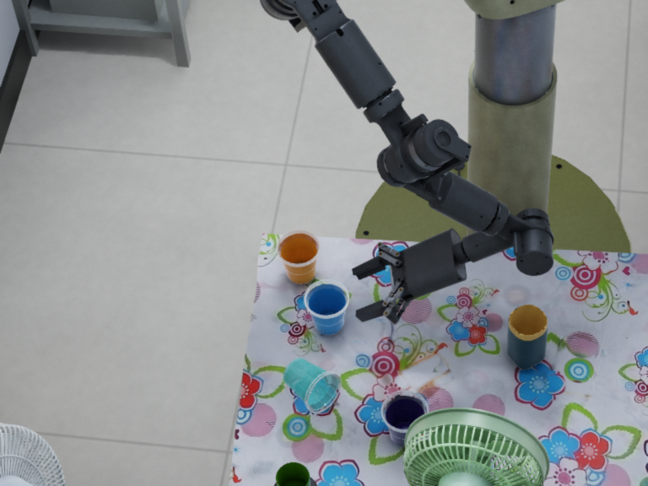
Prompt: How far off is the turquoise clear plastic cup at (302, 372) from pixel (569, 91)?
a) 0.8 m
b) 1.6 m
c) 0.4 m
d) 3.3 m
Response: b

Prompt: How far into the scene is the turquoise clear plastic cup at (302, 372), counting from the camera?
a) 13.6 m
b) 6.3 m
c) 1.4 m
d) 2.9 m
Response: d

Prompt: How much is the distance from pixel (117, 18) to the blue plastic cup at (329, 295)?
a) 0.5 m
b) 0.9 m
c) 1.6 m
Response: c

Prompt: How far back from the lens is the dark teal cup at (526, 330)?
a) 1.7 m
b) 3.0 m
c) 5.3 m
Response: b

